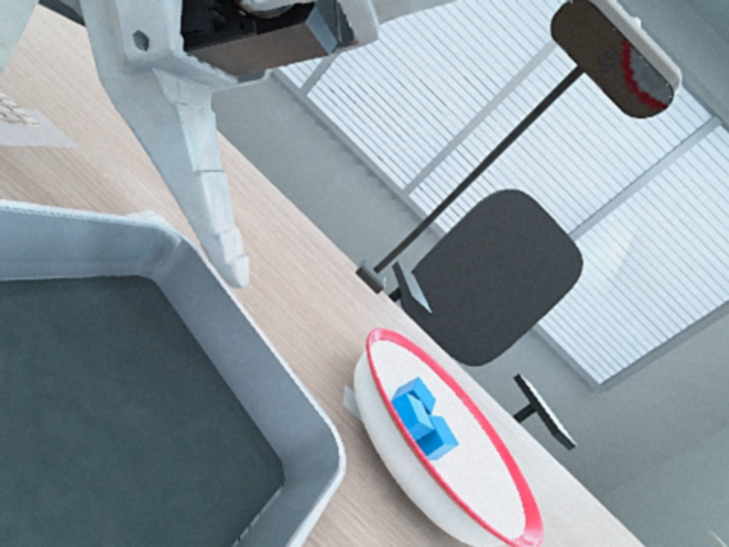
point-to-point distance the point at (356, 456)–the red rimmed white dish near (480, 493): 11 centimeters
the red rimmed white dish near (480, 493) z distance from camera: 25 centimeters
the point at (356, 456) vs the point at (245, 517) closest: the point at (245, 517)
